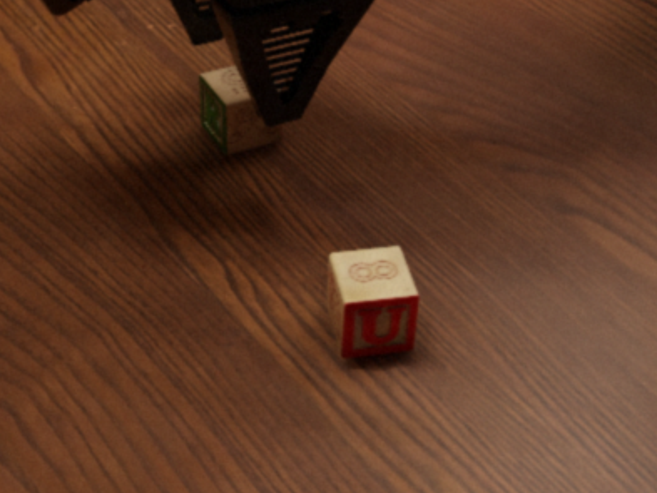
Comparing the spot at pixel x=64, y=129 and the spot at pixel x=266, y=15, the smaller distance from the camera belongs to the spot at pixel x=266, y=15.
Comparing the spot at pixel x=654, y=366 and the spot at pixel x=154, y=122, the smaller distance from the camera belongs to the spot at pixel x=654, y=366.
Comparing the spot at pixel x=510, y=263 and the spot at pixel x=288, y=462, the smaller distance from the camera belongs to the spot at pixel x=288, y=462.
